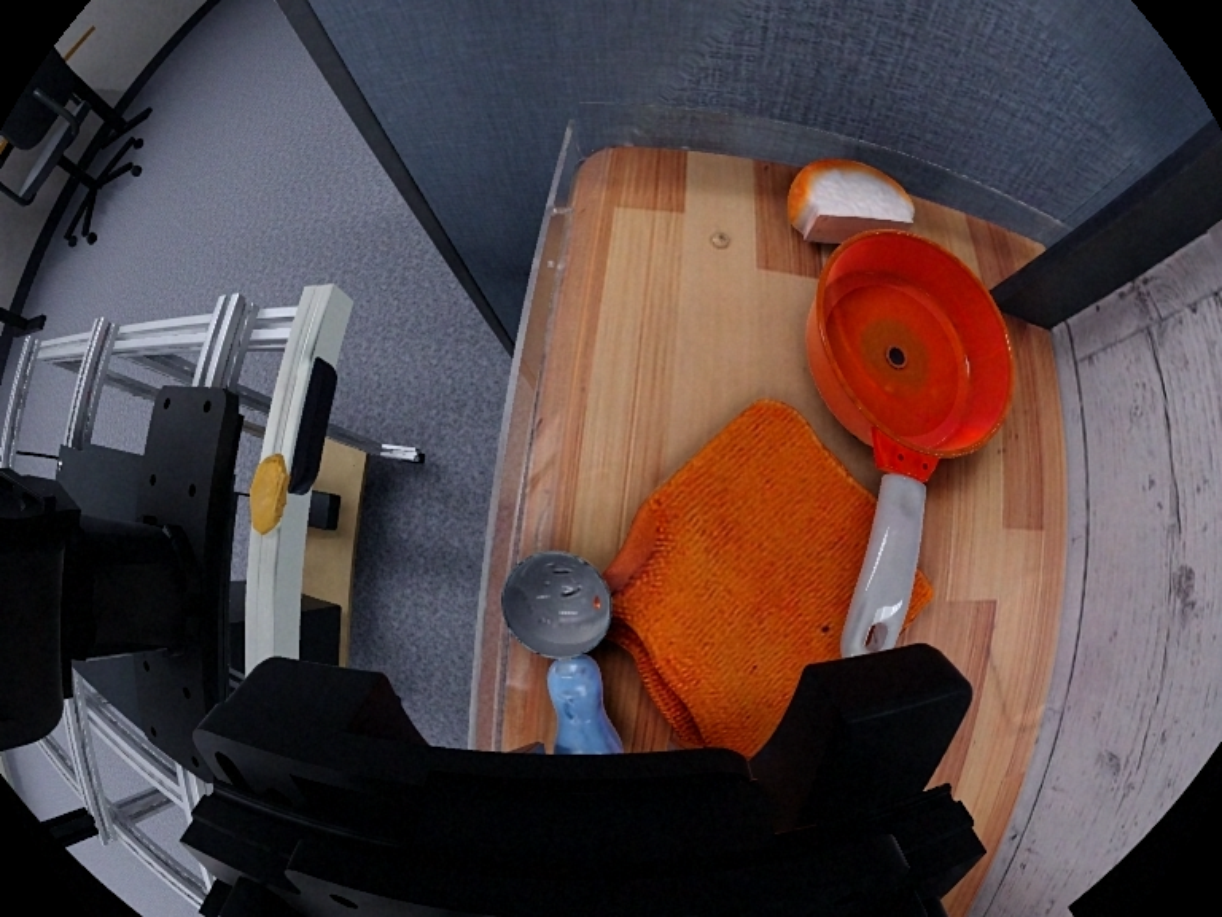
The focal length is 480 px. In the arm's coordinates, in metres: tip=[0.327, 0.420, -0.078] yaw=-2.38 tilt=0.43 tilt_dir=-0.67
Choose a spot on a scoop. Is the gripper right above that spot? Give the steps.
Scoop: at (530, 591)
Spot straight below the gripper: (608, 736)
Error right in the image: about -0.025 m
Error up in the image: about 0.055 m
Image right, in the arm's axes = (cos(yaw), sin(yaw)) = (cos(-2.38), sin(-2.38)) = (-0.724, -0.690)
Image up, in the arm's axes = (-sin(yaw), cos(yaw)) = (0.690, -0.724)
Move = error right * image right + error up * image up = -0.025 * (-0.724, -0.690) + 0.055 * (0.690, -0.724) = (0.056, -0.023) m
Goal = tip + move = (0.327, 0.420) + (0.056, -0.023) = (0.383, 0.397) m
Distance to move = sqrt(0.056^2 + (-0.023)^2) = 0.061 m
Lined up (within 0.02 m)? 0.061 >= 0.02, so no
